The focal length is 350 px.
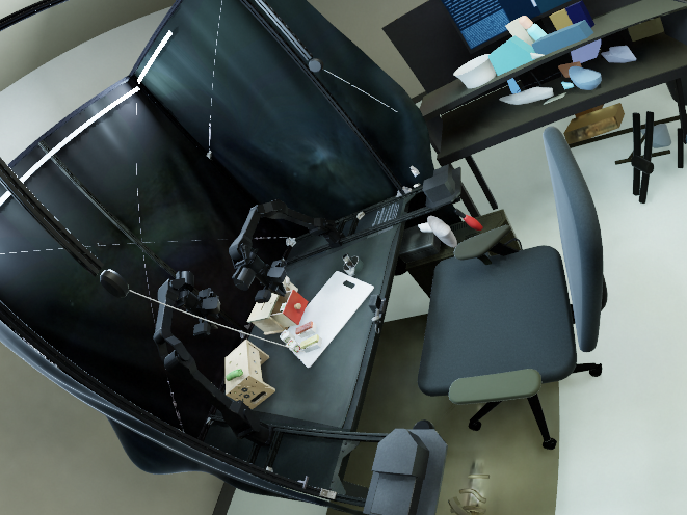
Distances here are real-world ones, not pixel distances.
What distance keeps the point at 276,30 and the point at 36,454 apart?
7.597ft

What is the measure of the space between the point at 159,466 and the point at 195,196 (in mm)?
1188

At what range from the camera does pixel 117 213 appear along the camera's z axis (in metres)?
1.22

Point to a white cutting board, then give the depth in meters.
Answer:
(325, 309), 1.293 meters

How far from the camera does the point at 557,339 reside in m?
0.80

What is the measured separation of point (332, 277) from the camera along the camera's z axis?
1420mm

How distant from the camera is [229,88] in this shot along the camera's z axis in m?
1.33

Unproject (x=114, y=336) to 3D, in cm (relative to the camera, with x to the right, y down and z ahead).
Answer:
(-86.2, 29.9, 109.5)

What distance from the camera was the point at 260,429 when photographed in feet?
3.16

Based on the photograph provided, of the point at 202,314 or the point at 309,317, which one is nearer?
the point at 202,314

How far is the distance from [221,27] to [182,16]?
217 millimetres

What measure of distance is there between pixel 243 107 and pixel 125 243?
0.76 metres

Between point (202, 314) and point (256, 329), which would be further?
point (256, 329)

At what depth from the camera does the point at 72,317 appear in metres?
0.98

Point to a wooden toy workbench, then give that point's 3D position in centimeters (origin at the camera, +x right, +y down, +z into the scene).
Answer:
[249,361], at (-33.3, 37.0, 116.9)

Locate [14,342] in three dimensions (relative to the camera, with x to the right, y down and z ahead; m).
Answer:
(-0.562, 0.144, 0.392)

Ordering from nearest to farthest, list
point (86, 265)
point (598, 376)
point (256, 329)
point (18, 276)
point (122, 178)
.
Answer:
1. point (86, 265)
2. point (18, 276)
3. point (598, 376)
4. point (122, 178)
5. point (256, 329)

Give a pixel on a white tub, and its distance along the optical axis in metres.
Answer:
(481, 74), 1.262 metres

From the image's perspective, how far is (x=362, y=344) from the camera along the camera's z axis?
1.05 m

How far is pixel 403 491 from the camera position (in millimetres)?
583
